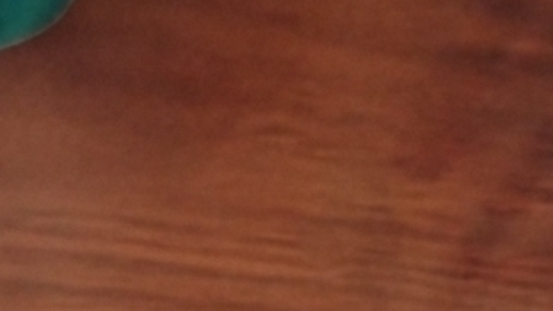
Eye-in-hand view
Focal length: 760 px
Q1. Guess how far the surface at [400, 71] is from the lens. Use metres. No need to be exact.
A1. 0.13 metres

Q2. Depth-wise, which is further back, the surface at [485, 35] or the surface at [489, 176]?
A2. The surface at [489, 176]

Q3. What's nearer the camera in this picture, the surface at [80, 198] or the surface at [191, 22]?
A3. The surface at [191, 22]

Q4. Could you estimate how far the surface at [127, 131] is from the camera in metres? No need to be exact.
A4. 0.13 metres

